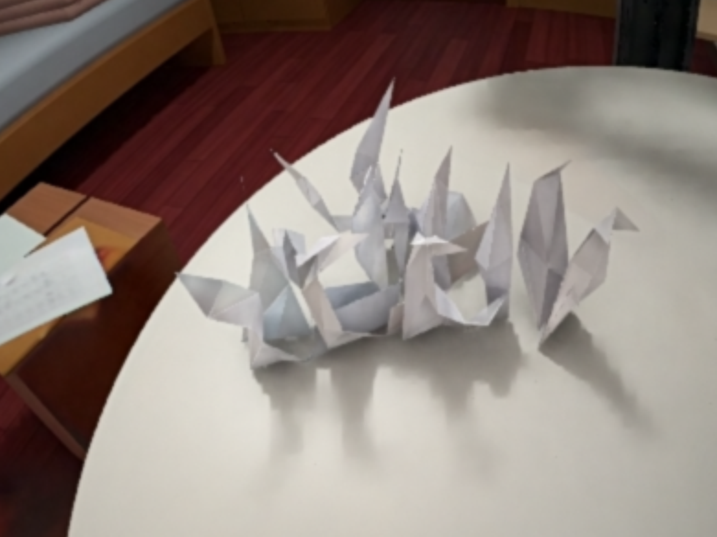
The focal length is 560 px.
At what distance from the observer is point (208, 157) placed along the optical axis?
194.4 cm

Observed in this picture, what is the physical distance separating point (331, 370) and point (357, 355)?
0.052 feet

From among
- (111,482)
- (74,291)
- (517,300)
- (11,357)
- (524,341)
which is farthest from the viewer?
(74,291)

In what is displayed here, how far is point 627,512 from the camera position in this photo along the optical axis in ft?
0.69

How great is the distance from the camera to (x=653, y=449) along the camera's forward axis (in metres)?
0.23

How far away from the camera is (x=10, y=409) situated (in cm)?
119.4

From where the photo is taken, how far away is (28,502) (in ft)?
3.29

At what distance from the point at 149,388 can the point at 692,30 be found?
95.9 cm

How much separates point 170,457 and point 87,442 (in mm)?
756

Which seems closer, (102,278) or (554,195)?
(554,195)

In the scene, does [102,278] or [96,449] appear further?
[102,278]

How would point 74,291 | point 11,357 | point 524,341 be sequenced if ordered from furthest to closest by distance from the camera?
point 74,291 > point 11,357 > point 524,341

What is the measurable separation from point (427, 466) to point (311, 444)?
2.19 inches

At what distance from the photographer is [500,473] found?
0.23m

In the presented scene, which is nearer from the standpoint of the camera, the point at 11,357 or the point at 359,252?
the point at 359,252

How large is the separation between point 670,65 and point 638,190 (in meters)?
0.68

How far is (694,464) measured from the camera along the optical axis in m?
0.22

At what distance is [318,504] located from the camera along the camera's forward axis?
0.23 meters

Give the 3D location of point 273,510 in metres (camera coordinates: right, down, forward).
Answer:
(-0.036, 0.108, 0.230)

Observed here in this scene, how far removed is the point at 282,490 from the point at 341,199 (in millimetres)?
213

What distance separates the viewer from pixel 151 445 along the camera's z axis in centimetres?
25.7

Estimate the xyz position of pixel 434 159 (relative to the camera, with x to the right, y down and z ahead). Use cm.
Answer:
(5.8, -8.2, 41.3)

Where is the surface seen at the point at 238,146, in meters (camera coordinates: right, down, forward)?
(-0.434, -0.451, 1.974)
